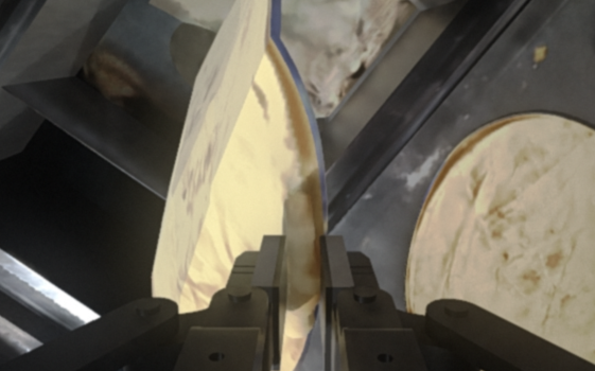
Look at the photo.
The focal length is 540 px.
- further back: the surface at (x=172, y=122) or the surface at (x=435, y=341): The surface at (x=172, y=122)
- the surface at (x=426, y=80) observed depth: 472 mm
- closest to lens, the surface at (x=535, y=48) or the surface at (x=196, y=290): The surface at (x=196, y=290)
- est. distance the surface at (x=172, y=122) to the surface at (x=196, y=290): 473 mm
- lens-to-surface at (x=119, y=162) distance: 524 mm
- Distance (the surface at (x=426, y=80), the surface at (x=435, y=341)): 395 mm
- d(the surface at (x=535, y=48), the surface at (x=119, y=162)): 389 mm
